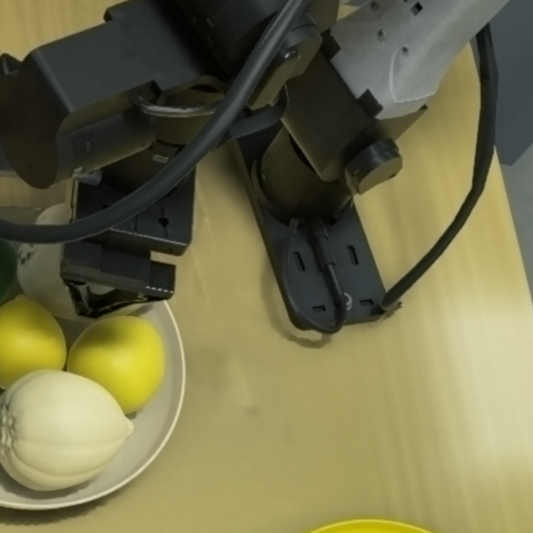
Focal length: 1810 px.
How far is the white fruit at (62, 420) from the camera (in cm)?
99.8
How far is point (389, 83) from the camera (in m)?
1.040
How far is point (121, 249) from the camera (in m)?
0.954
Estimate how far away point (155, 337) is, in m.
1.059
